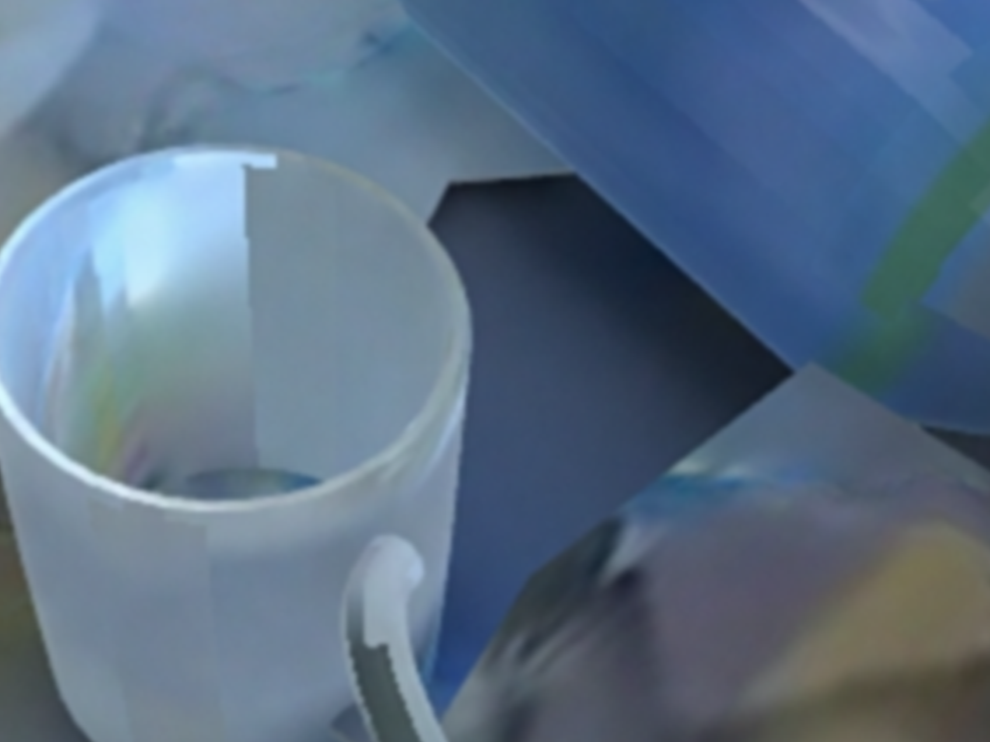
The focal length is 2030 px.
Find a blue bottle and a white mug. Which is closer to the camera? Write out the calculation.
Blue bottle: at (981, 201), depth: about 35.6 cm
White mug: at (246, 544), depth: about 29.7 cm
Comparison: 29.7 < 35.6
Closer to the camera: white mug
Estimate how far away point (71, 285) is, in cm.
33.5
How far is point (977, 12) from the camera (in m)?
0.363
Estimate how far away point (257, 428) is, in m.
0.390
